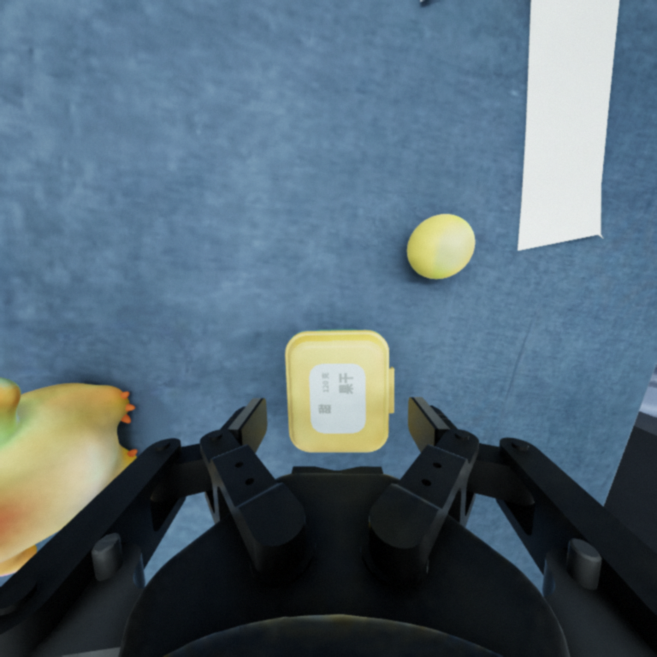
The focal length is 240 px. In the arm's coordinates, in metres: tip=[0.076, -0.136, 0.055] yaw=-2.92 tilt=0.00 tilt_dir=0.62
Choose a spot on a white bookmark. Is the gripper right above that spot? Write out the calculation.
White bookmark: at (553, 95)
Where the gripper would land: (336, 398)
Error right in the picture ≈ 0.186 m
Error up in the picture ≈ 0.232 m
Picture right, in the arm's axes = (cos(yaw), sin(yaw)) = (cos(-2.92), sin(-2.92)) = (-0.976, -0.220)
Picture up, in the arm's axes = (-sin(yaw), cos(yaw)) = (0.220, -0.976)
Move = error right × picture right + error up × picture up = 0.186 × (-0.976, -0.220) + 0.232 × (0.220, -0.976) = (-0.130, -0.267) m
New position = tip + move = (0.076, -0.136) + (-0.130, -0.267) = (-0.054, -0.403) m
Distance to move = √((-0.130)² + (-0.267)²) = 0.297 m
Lined up (within 0.02 m)? 0.297 ≥ 0.02, so no
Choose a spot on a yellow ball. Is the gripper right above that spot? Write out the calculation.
Yellow ball: at (437, 235)
Where the gripper would land: (336, 398)
Error right in the picture ≈ 0.075 m
Error up in the picture ≈ 0.111 m
Picture right, in the arm's axes = (cos(yaw), sin(yaw)) = (cos(-2.92), sin(-2.92)) = (-0.976, -0.220)
Picture up, in the arm's axes = (-sin(yaw), cos(yaw)) = (0.220, -0.976)
Move = error right × picture right + error up × picture up = 0.075 × (-0.976, -0.220) + 0.111 × (0.220, -0.976) = (-0.049, -0.125) m
New position = tip + move = (0.076, -0.136) + (-0.049, -0.125) = (0.027, -0.261) m
Distance to move = √((-0.049)² + (-0.125)²) = 0.134 m
Lined up (within 0.02 m)? 0.134 ≥ 0.02, so no
